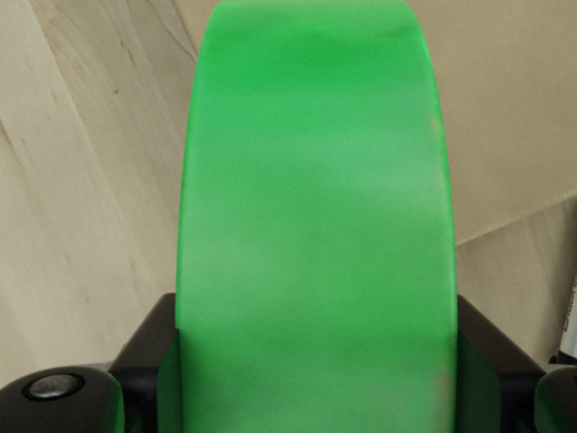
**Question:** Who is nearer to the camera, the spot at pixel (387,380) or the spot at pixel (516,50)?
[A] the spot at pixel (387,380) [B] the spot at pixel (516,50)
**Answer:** A

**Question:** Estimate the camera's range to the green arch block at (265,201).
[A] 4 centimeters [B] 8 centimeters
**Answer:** B

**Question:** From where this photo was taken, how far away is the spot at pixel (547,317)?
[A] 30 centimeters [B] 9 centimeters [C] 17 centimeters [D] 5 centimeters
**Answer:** A

